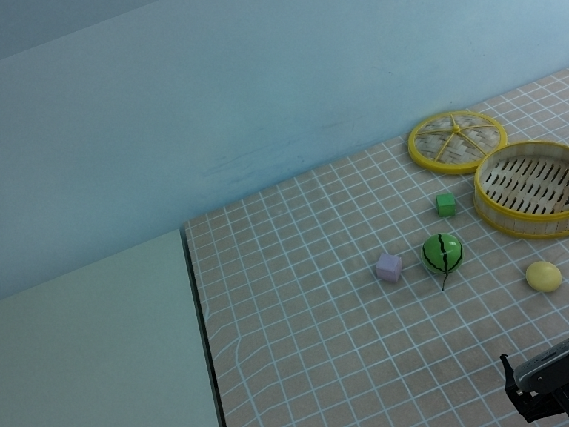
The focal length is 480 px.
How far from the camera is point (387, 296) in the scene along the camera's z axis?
907 millimetres

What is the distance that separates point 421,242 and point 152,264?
61.5 cm

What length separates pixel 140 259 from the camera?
1155mm

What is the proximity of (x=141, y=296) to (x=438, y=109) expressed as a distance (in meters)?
0.851

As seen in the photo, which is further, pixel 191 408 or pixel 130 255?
pixel 130 255

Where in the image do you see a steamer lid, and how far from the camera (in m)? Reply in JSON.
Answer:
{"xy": [457, 133], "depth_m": 1.123}

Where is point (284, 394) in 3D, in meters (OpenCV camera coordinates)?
(-0.001, 0.308, 0.822)

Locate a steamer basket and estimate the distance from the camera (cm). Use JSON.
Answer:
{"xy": [554, 159], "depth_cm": 100.8}

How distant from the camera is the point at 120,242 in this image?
118.5 centimetres

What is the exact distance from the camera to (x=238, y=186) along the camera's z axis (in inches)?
46.54

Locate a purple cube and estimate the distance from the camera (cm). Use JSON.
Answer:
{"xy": [385, 269], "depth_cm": 90.4}

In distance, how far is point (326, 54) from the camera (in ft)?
3.378

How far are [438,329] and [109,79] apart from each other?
0.767 meters

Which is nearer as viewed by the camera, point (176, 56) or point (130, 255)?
point (176, 56)

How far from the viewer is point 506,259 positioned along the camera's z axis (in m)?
0.898

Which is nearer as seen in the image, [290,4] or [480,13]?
[290,4]

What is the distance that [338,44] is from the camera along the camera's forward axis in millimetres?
1022

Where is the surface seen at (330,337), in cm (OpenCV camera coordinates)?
(8.3, 22.6, 87.5)

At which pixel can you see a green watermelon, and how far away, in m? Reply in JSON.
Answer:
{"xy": [439, 251], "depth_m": 0.863}

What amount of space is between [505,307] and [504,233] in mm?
170

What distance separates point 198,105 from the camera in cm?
101.7

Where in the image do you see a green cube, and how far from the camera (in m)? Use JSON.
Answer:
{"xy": [447, 203], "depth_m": 0.986}
